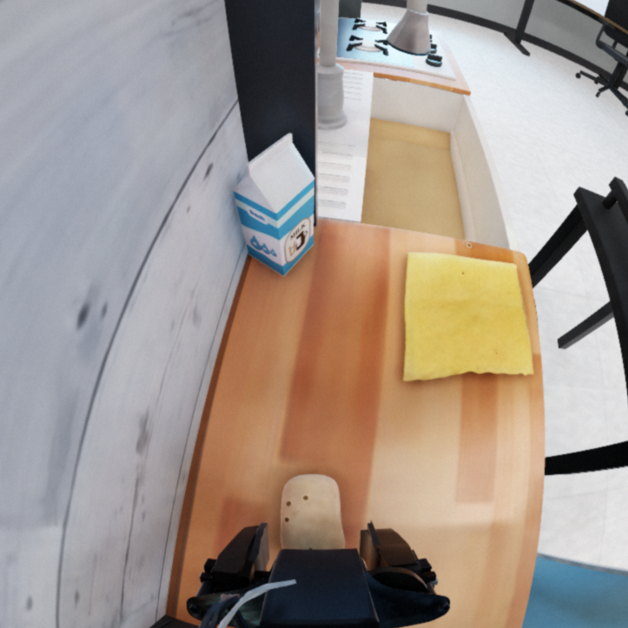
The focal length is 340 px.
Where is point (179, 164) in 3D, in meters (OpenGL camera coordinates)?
(-0.062, 0.068, -0.136)

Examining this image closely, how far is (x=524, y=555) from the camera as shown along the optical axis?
0.546ft

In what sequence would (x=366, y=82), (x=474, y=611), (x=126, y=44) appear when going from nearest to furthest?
(x=126, y=44) → (x=474, y=611) → (x=366, y=82)

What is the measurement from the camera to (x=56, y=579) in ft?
0.221

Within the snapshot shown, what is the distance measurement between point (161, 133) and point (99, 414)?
11.3 cm

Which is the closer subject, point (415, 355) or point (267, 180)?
point (267, 180)

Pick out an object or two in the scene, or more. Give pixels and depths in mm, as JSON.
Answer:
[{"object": "yellow cloth", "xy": [454, 331], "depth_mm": 237}]

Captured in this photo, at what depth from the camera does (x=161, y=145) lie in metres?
0.117

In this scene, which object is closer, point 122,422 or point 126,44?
point 126,44

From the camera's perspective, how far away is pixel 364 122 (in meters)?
0.366

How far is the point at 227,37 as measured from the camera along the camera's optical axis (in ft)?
0.459

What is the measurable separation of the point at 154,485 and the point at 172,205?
0.142 m

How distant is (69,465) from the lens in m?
0.086

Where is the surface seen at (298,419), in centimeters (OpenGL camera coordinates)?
(-1.0, -7.0, -21.7)

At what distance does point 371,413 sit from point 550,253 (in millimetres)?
489

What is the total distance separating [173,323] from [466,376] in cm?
20.0

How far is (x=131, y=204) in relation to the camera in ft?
0.355

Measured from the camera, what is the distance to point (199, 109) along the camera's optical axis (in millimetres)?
139
